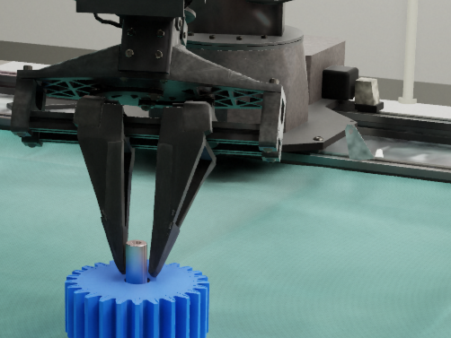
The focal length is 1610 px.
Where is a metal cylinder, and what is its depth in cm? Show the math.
Pixel: (136, 269)
Opposite edges: (136, 239), (136, 284)
Span in the image = 284 - 239 = 45 px
True span ≈ 2.5 cm
Distance = focal length × true span / span in the image = 1610 × 2.5 / 45 = 89.4 cm
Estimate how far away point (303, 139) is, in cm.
131.0
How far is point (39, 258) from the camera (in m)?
1.090
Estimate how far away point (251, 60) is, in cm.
130.5
